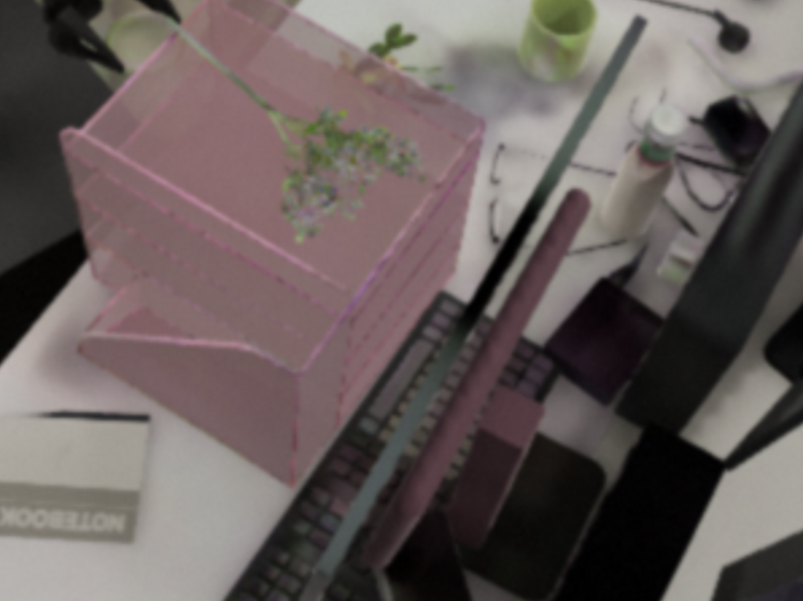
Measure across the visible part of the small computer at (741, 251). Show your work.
Actual span ≈ 7.5 cm
Endpoints: (711, 235), (781, 274)
Span in pixels = √((781 − 711)² + (274 − 235)²) = 80 px
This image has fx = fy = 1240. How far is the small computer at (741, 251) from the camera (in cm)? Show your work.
Distance from the camera = focal length × actual span / span in pixels = 1240 × 7.5 / 80 = 116.2 cm
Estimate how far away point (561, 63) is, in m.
1.484
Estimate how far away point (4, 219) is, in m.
1.936
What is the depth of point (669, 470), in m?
1.231
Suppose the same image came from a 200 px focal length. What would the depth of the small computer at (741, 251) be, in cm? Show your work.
Distance from the camera = focal length × actual span / span in pixels = 200 × 7.5 / 80 = 18.8 cm
